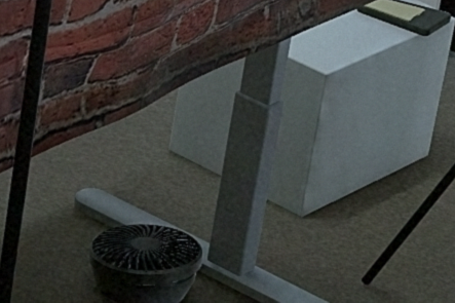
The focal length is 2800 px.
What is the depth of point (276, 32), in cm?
429.9
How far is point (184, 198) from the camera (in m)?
5.50
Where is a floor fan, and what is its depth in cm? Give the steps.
Location: (151, 265)
Opposite edges: (90, 263), (202, 263)
Size in pixels = 202 − 90 = 112 px
Real size ≈ 20.3 cm
Depth = focal length × real size / size in pixels = 2800 × 20.3 / 112 = 507.5 cm
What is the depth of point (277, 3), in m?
4.28
